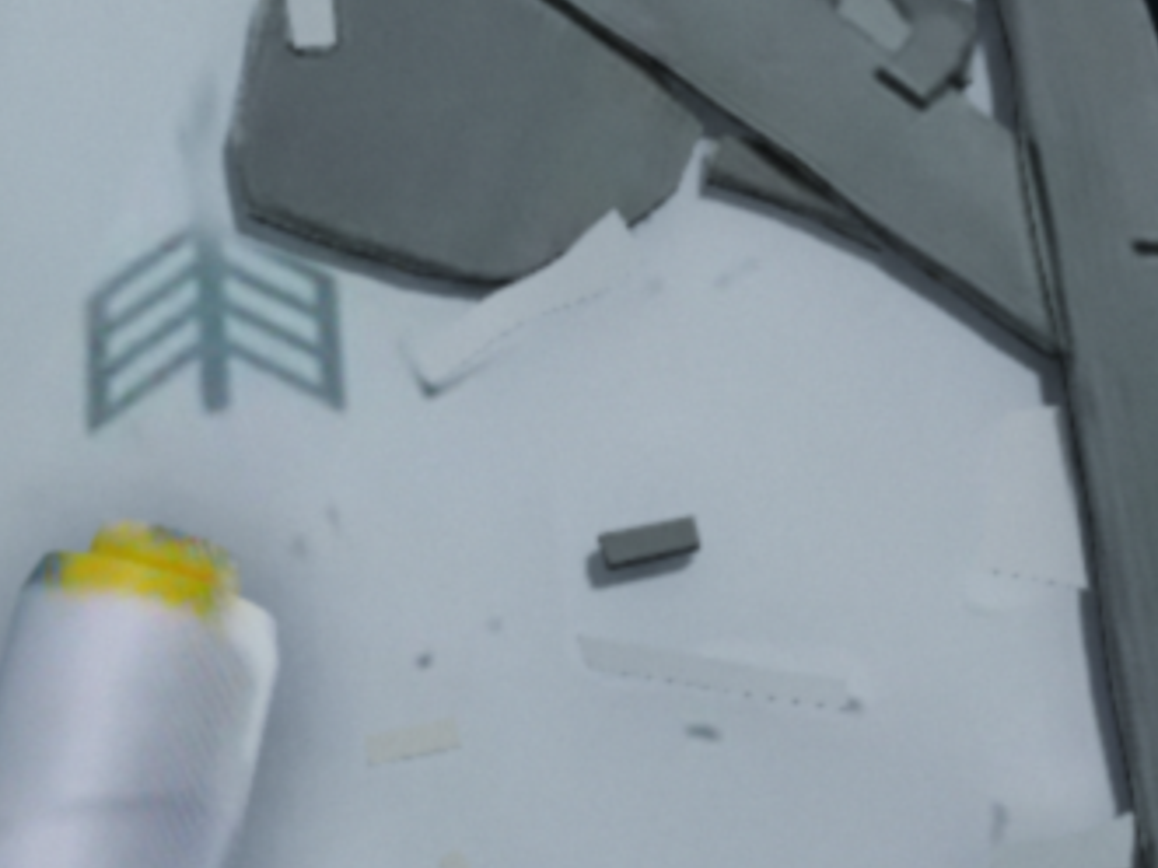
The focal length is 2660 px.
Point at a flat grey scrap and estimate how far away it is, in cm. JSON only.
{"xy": [558, 117], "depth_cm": 24.8}
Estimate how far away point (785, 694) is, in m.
0.219
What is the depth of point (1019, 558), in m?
0.226
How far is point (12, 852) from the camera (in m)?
0.197
